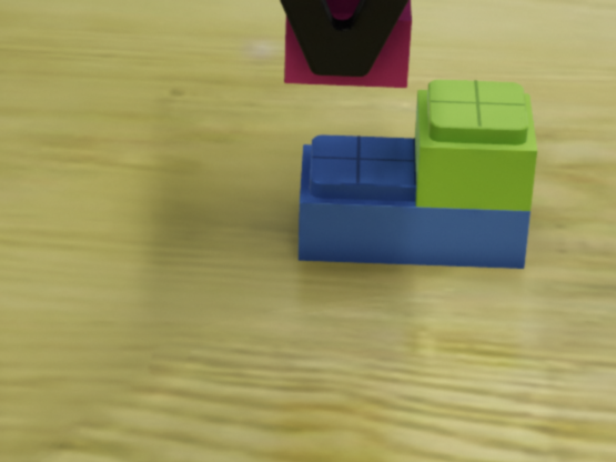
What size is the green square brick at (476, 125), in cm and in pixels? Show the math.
True size ≈ 3.7 cm
Edge pixels: (473, 208), (478, 81)
Apparent size = √((478 − 473)² + (208 − 81)²) = 127 px
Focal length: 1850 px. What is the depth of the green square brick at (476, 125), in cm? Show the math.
Depth = focal length × true size ÷ apparent size = 1850 × 3.7 ÷ 127 = 53.9 cm
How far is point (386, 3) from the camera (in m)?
0.455
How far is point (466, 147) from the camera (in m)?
0.497
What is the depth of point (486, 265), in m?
0.520
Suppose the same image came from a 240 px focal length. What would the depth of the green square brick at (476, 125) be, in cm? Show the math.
Depth = focal length × true size ÷ apparent size = 240 × 3.7 ÷ 127 = 7.0 cm
